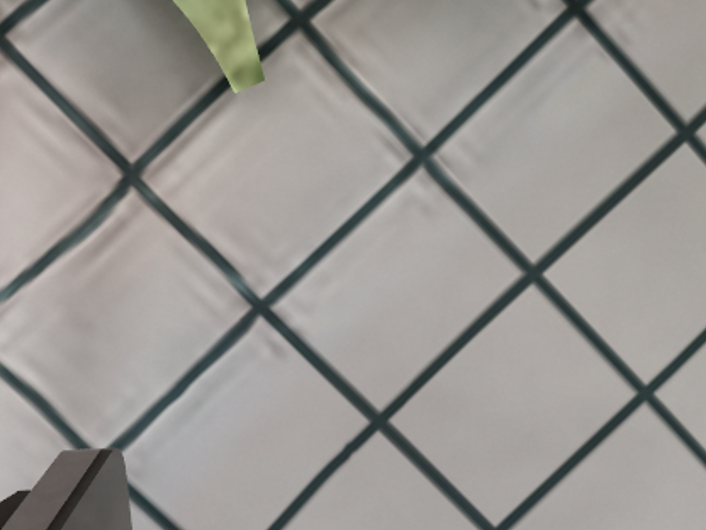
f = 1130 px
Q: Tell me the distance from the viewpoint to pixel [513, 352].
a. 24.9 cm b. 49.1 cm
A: a. 24.9 cm
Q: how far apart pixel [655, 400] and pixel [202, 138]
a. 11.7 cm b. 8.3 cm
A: a. 11.7 cm
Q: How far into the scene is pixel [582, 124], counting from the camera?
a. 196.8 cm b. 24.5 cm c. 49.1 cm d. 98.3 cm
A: b. 24.5 cm
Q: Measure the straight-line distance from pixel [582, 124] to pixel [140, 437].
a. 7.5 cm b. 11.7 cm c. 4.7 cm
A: b. 11.7 cm
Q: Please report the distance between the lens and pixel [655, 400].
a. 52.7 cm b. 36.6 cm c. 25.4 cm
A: c. 25.4 cm
